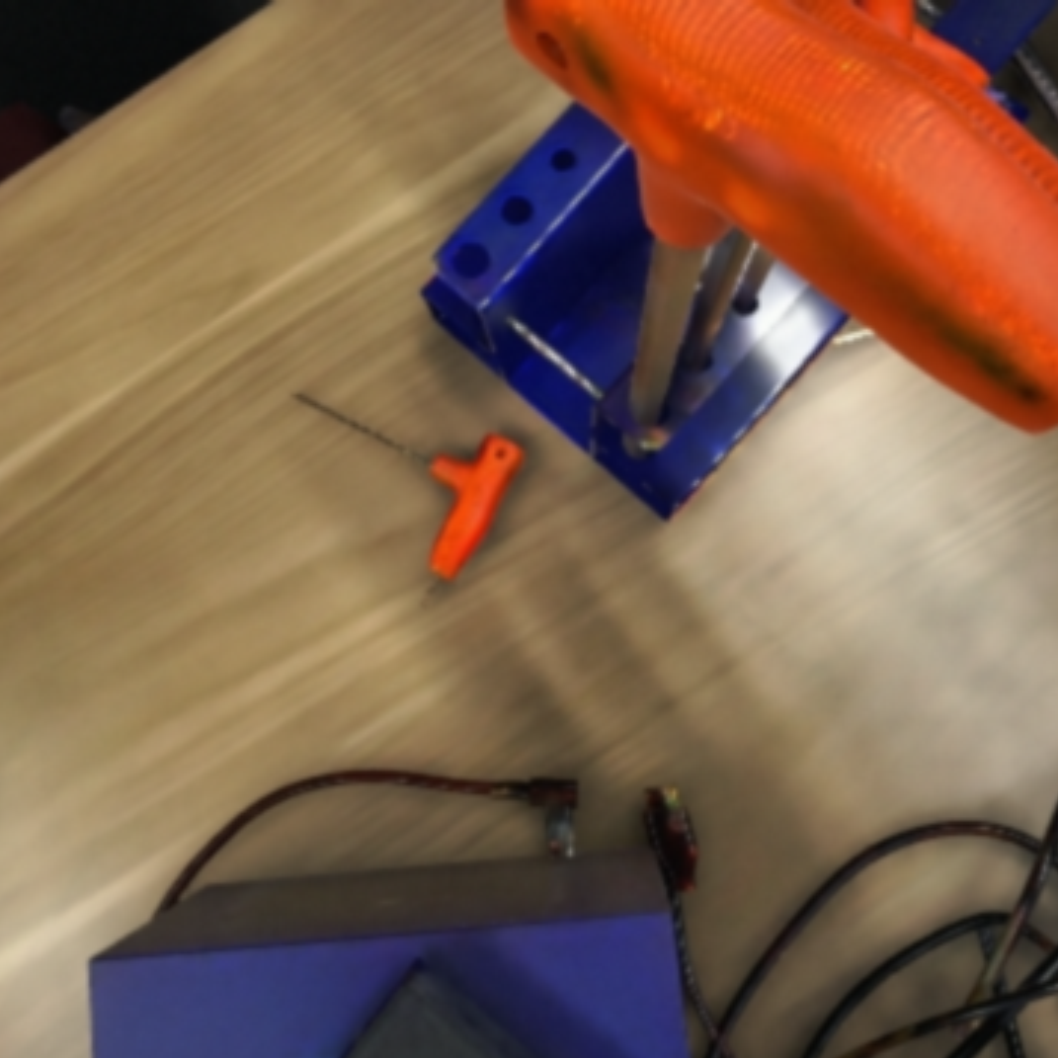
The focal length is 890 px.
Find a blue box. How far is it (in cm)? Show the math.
Pixel: (437, 899)
Endpoints: (151, 919), (660, 877)
Size in the image = sqrt((660 - 151)^2 + (919 - 877)^2) = 511 px
Real size ≈ 17.0 cm
Distance from the camera = focal length * real size / size in the image = 890 * 17.0 / 511 = 29.6 cm
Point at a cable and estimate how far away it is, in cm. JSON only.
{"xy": [558, 813], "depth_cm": 32.7}
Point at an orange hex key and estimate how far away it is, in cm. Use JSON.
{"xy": [772, 114], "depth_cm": 10.5}
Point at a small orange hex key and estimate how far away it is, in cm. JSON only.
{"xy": [484, 484], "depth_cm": 33.9}
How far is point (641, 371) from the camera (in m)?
0.227
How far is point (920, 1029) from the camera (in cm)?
26.0
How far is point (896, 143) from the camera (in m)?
0.101
